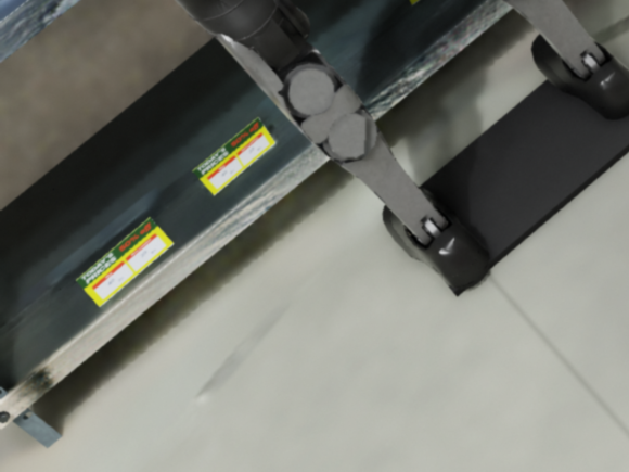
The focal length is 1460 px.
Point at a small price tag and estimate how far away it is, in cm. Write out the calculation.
Pixel: (119, 262)
Edge pixels: (88, 293), (161, 230)
Size in pixels = √((161 - 88)² + (293 - 230)²) = 96 px
Physical size ≈ 11.9 cm
Depth = focal length × physical size / size in pixels = 1460 × 11.9 / 96 = 181.0 cm
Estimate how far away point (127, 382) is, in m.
1.843
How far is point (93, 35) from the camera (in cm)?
207.4
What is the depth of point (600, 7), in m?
1.854
